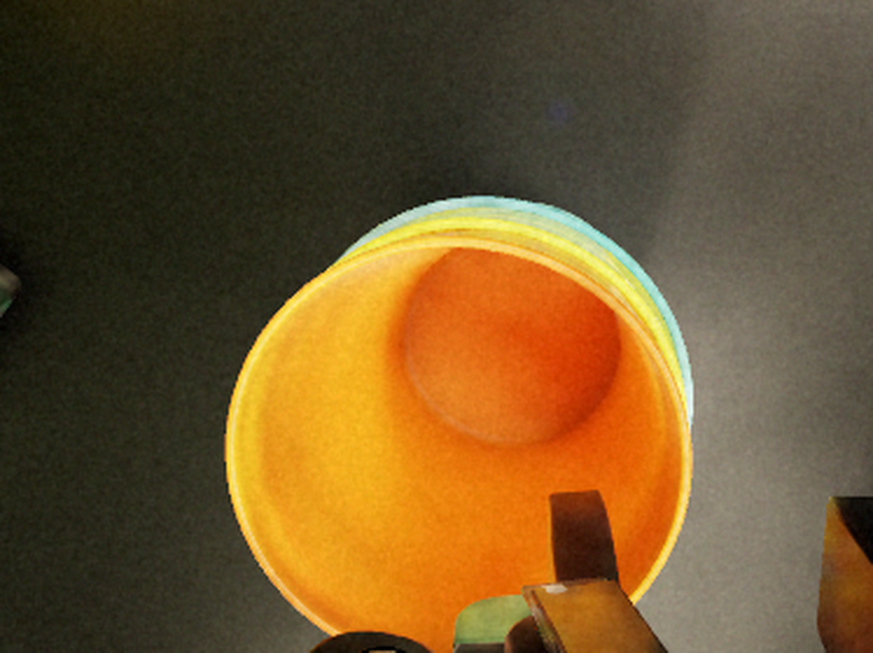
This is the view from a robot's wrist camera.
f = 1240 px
How far do I shift left or right to line up with pixel column 848, row 8? Give it in m.
Right 0.053 metres.
I want to point straight at pixel column 848, row 8. In my camera view, up or down?
Up.
The gripper needs to line up with pixel column 127, row 325; what side-to-side move does that take? Give it in m.
Left 0.130 metres.
If we only count the gripper's forward direction, how far is pixel column 127, row 325 from the fingertips? Give it in m.
0.168 metres.
